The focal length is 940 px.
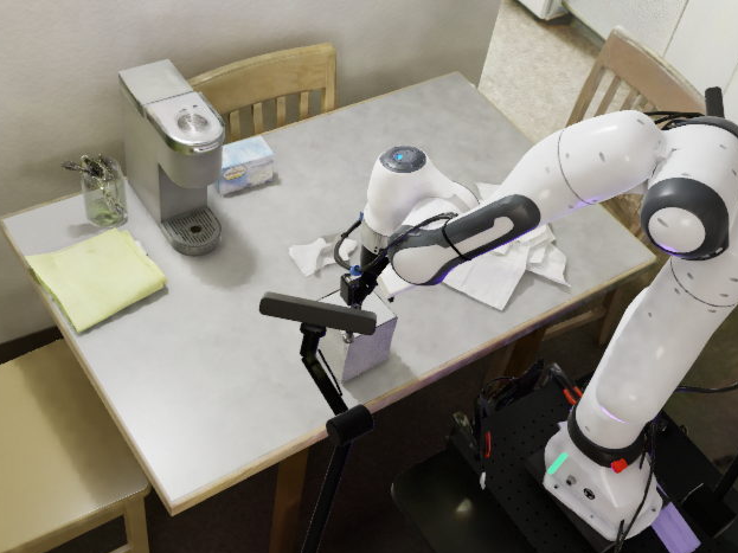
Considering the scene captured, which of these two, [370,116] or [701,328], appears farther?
[370,116]

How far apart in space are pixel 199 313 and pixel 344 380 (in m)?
0.32

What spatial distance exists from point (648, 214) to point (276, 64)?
1262 millimetres

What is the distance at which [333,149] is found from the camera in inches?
87.03

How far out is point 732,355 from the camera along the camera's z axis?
2.96 metres

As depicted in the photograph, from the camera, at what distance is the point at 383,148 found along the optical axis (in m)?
2.24

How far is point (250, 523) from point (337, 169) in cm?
92.2

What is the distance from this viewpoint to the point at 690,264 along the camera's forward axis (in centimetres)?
122.7

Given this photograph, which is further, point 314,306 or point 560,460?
point 560,460

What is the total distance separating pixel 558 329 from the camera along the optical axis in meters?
2.69

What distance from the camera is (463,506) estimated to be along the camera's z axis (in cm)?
167.6

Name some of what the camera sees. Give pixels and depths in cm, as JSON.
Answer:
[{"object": "small blue box", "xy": [252, 153], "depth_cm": 204.7}, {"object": "grey coffee maker", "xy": [175, 117], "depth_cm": 175.1}, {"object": "yellow-green folded cloth", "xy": [88, 283], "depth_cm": 182.4}, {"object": "glass jar", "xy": [111, 192], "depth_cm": 188.4}, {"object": "wooden chair", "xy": [649, 68], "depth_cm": 242.5}]

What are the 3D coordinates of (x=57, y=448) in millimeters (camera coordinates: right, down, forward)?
(-640, 353, 1950)

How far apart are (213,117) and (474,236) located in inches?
26.84

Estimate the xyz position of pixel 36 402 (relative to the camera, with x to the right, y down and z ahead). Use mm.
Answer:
(-705, 266, 2015)

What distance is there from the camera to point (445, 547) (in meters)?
1.62

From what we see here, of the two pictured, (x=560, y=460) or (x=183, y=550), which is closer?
(x=560, y=460)

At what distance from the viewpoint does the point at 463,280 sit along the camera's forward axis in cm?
196.7
